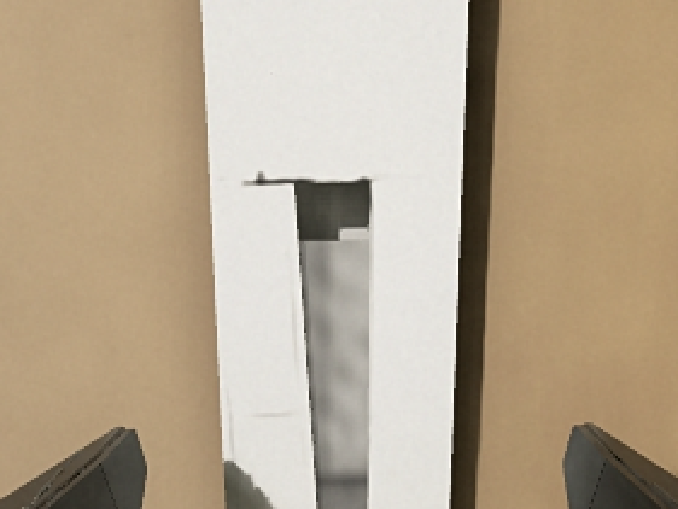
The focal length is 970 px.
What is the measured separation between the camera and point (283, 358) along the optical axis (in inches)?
6.73

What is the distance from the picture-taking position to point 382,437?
175 millimetres

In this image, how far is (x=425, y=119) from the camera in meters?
0.157

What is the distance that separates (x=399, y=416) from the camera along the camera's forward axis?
0.174 metres

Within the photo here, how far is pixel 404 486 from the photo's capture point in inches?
7.03

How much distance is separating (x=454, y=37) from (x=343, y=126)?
2.3 cm

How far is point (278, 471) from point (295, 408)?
1.3cm

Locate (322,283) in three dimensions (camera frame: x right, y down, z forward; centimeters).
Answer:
(-0.3, 0.5, 16.9)

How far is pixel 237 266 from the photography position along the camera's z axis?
0.544 ft

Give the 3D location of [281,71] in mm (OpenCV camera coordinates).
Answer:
(-9, -29, 155)

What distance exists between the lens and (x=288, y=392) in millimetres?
173

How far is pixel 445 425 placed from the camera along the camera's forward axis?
0.572ft
